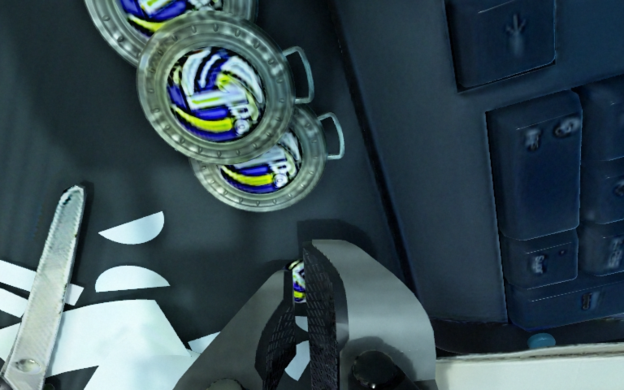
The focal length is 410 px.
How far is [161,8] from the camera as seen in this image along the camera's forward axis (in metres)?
0.09

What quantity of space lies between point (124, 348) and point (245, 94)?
0.336ft

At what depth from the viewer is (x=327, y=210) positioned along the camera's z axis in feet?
0.39

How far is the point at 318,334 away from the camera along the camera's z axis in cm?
10.6

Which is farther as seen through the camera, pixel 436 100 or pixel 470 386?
pixel 470 386

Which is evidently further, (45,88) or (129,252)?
(129,252)

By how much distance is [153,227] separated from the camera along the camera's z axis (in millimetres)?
116

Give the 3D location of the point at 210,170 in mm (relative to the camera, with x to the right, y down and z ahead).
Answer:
(-27, -7, 107)

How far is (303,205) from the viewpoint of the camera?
0.384ft

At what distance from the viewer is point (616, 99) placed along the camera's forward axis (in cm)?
8.4

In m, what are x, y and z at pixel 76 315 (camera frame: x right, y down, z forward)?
(-0.077, 0.039, 0.132)

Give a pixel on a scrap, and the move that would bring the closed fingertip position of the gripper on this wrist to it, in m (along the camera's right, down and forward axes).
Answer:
(147, 227), offset (-0.043, -0.016, -0.014)

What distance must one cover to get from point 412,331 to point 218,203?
0.206 ft

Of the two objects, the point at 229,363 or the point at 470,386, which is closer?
the point at 229,363

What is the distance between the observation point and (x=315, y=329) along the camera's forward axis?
4.19 inches

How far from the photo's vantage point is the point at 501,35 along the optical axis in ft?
0.26

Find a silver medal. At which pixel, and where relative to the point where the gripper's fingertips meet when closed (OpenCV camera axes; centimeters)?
[243,103], offset (-1.2, -4.7, -3.5)

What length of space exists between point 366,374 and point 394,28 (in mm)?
68

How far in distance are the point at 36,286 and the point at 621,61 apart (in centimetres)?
15.9

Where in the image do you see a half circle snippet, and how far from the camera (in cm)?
[106,283], 12.6 cm
